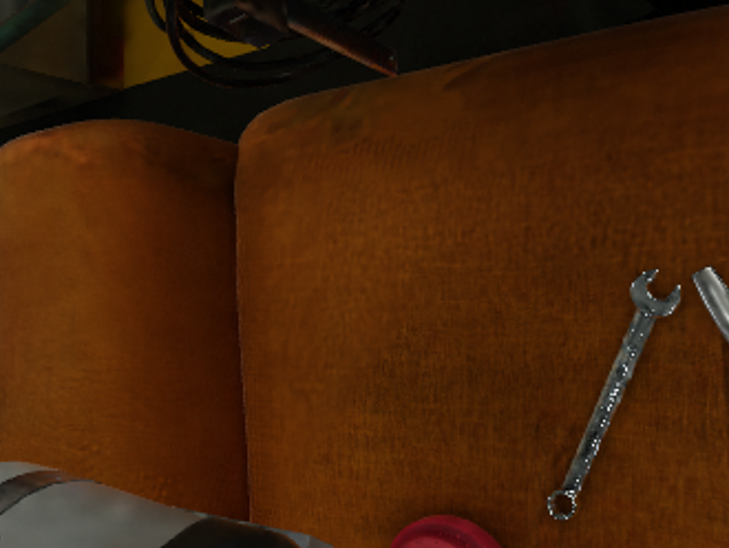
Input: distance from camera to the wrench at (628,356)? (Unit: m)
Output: 0.546 m.
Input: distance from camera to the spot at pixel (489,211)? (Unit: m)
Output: 0.608 m.
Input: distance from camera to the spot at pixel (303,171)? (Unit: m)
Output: 0.713 m.
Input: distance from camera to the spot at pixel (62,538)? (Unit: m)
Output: 0.257 m.
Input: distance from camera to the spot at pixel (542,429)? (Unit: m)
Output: 0.582 m.
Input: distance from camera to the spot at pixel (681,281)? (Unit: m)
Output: 0.535 m.
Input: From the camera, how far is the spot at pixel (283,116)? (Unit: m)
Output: 0.765 m.
